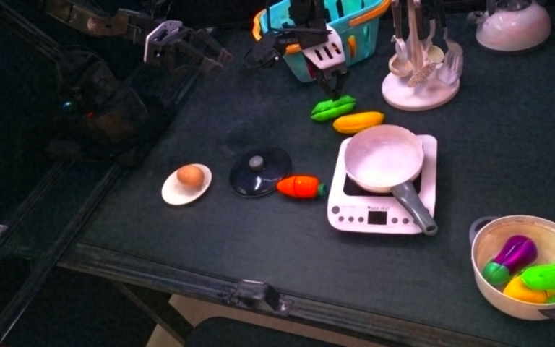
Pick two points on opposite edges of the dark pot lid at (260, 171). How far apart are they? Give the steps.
True span ≈ 12.0 cm
Edges: (230, 187), (289, 157)
Apparent span = √((289 - 230)² + (187 - 157)²) = 66 px
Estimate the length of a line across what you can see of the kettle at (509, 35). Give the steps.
True span ≈ 7.8 cm
Edges: (509, 11), (509, 55)
Apparent span = 55 - 11 = 44 px
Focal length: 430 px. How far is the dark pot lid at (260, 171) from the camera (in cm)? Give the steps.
Depth = focal length · true span / apparent span = 430 · 12.0 / 66 = 78.2 cm
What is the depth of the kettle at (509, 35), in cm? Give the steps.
Depth = focal length · true span / apparent span = 430 · 7.8 / 44 = 76.2 cm
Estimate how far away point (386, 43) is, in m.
0.953
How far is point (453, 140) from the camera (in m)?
0.712
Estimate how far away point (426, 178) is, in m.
0.633
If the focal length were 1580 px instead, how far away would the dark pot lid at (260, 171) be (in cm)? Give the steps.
Depth = focal length · true span / apparent span = 1580 · 12.0 / 66 = 287.3 cm
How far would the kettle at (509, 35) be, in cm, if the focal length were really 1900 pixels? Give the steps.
Depth = focal length · true span / apparent span = 1900 · 7.8 / 44 = 336.8 cm
